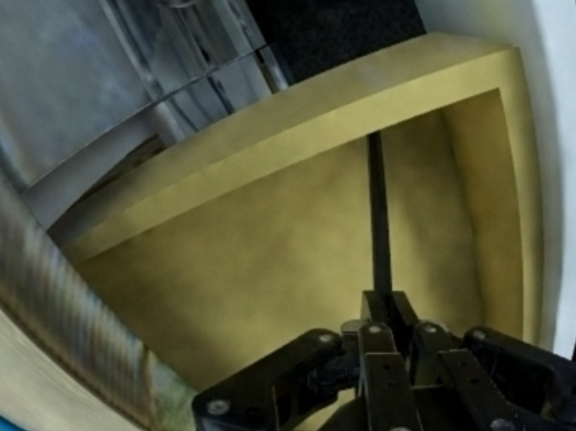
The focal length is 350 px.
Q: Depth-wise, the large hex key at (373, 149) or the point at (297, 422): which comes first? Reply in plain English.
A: The point at (297, 422), by the look of it.
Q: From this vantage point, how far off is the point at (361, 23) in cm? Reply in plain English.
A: Depth: 77.9 cm.
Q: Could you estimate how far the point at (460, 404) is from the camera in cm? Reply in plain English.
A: Roughly 7.4 cm.
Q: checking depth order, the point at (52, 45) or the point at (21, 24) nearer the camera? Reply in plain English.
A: The point at (21, 24) is nearer the lens.
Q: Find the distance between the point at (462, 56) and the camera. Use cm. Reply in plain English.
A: Somewhere near 11.3 cm.
